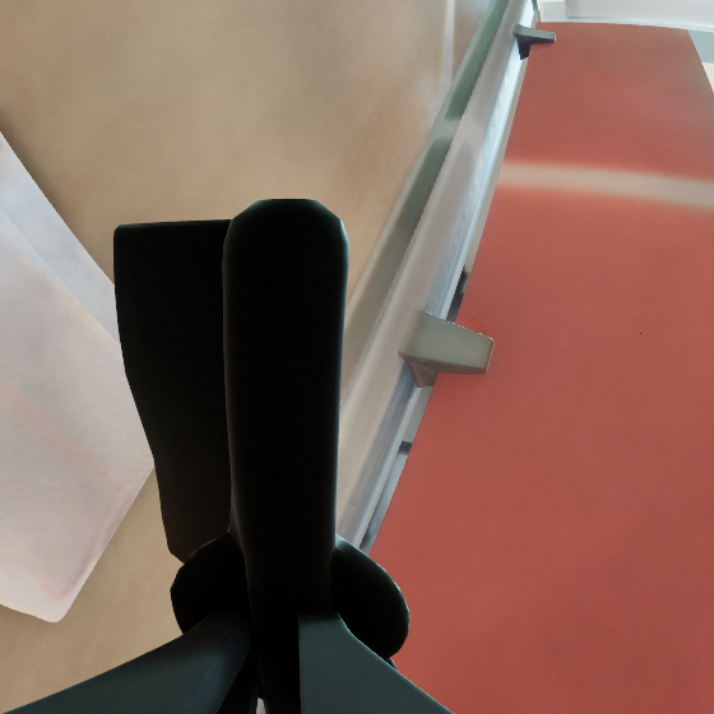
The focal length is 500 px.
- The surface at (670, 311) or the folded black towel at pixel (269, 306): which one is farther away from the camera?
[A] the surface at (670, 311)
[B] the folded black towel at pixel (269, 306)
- A
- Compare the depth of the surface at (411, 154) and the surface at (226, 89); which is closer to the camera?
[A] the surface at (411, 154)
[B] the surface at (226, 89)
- B
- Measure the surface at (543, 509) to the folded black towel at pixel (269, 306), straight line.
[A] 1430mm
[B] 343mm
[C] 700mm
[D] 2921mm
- B
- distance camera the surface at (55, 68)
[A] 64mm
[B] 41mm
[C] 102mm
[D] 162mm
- D
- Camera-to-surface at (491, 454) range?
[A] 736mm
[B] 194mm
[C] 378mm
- C
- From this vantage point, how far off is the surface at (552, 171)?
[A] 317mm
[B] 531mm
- B
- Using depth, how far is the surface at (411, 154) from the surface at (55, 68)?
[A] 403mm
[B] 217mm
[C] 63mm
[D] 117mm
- A
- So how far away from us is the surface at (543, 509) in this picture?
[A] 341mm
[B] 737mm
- A
